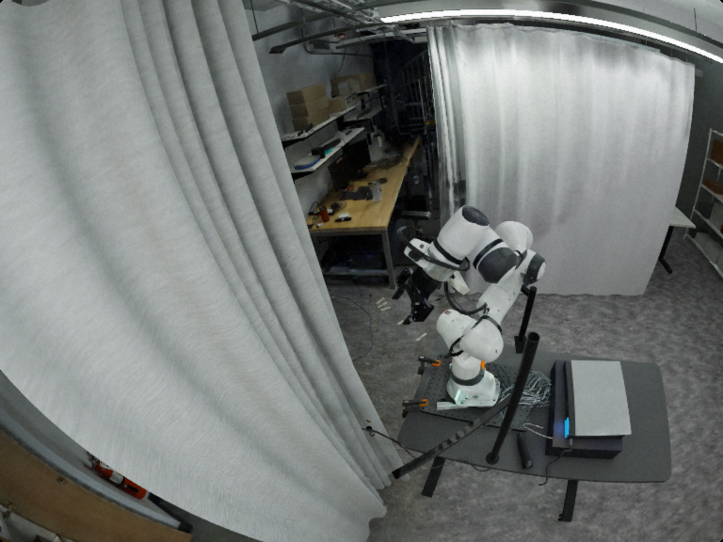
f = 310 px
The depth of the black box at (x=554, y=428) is 87.3 centimetres.
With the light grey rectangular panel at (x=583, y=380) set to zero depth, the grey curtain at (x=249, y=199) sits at -36.2 centimetres.
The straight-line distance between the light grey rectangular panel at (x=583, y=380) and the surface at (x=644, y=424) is 40.6 centimetres.
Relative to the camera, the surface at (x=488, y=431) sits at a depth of 102.9 centimetres.
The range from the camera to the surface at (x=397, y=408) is 218.2 centimetres.
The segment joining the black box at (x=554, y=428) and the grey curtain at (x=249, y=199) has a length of 120.4 centimetres.
